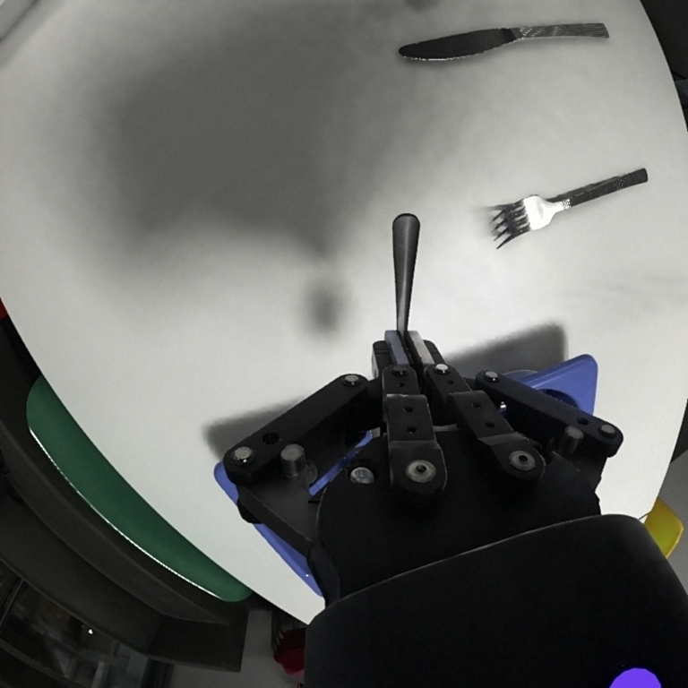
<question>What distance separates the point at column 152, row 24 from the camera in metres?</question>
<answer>0.150 m</answer>
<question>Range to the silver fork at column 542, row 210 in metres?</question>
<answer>0.219 m</answer>
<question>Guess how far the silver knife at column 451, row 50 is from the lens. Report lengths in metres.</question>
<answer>0.168 m</answer>
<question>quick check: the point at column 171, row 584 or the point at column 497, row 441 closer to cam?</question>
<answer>The point at column 497, row 441</answer>
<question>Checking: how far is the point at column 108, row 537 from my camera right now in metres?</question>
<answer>1.002 m</answer>
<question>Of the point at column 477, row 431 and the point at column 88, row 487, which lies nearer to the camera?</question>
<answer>The point at column 477, row 431</answer>
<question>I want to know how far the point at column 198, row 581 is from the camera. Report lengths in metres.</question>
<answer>0.412 m</answer>
